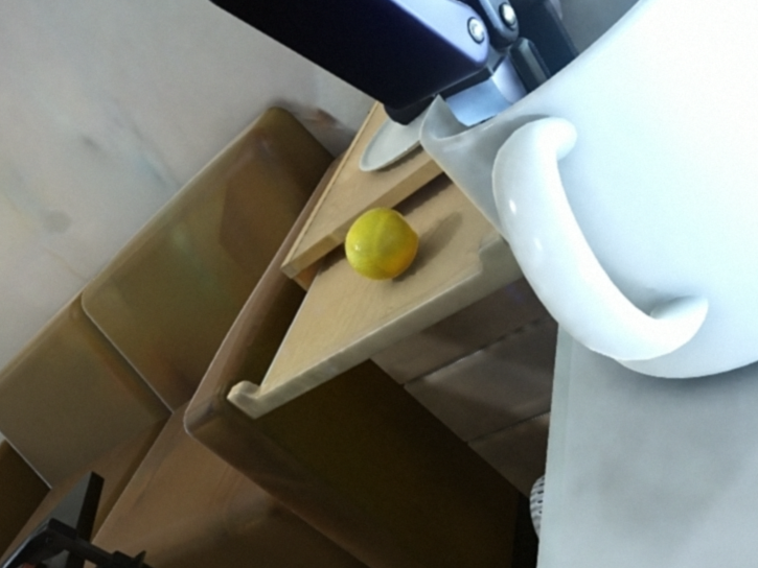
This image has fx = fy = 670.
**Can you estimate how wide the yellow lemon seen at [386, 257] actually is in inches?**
2.6

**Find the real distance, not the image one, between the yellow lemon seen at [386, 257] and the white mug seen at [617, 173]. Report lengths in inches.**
18.8

